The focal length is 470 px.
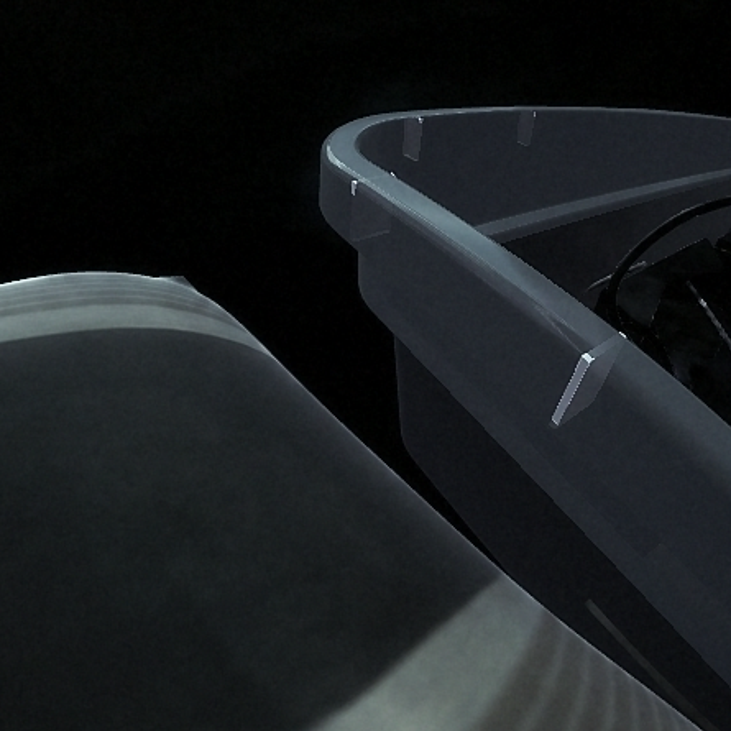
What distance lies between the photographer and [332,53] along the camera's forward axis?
0.430ft

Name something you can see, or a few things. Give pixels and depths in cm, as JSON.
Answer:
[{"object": "black cables", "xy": [652, 299], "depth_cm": 25.8}]

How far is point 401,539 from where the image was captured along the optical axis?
2.57 inches

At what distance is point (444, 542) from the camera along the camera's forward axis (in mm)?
72

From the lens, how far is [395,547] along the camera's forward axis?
0.06m

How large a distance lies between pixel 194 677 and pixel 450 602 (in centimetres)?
3.6

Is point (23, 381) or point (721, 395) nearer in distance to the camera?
point (23, 381)

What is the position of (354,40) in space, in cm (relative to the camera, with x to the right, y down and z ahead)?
(-0.5, -10.7, 13.0)

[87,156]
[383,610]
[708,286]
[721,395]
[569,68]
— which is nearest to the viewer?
[383,610]

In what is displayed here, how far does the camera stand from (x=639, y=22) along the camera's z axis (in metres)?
0.15

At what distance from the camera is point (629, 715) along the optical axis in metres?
0.04

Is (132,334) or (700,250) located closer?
(132,334)

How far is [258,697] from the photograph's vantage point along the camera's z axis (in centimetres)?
3.3

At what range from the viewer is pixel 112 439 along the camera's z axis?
53 mm

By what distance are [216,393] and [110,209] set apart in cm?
11.0

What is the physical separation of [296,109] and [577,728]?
168 millimetres

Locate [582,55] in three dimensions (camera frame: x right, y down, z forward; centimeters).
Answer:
(9.2, -13.3, 15.7)

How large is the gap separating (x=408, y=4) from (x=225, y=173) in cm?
8.6
